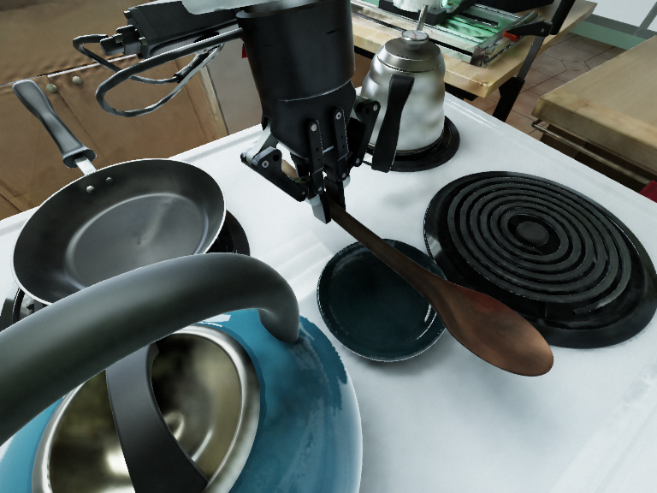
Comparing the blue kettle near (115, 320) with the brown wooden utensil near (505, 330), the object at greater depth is the brown wooden utensil.
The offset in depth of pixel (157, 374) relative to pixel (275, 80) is -34 mm.
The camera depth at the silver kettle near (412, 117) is 403 mm.
